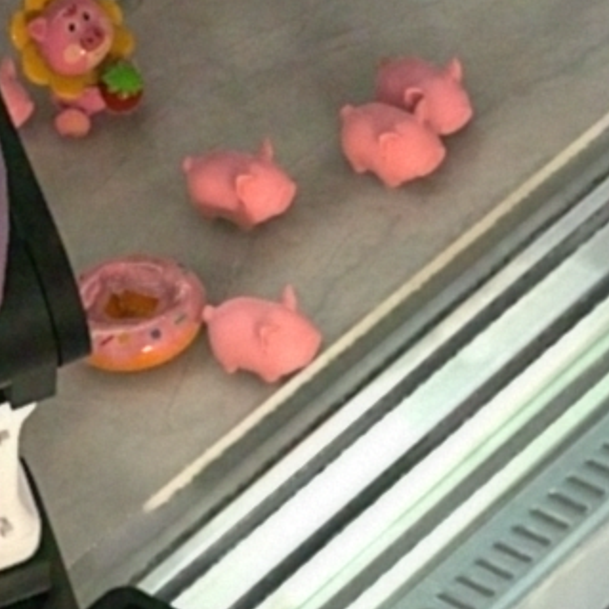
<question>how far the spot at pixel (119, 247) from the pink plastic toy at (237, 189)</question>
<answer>0.2 ft</answer>
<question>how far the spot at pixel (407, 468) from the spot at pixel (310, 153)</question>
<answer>0.7 ft</answer>
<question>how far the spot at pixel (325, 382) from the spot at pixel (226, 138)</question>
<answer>0.5 ft</answer>
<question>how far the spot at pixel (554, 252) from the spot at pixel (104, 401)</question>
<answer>0.7 ft</answer>
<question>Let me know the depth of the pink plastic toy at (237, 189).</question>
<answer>6.1 ft</answer>
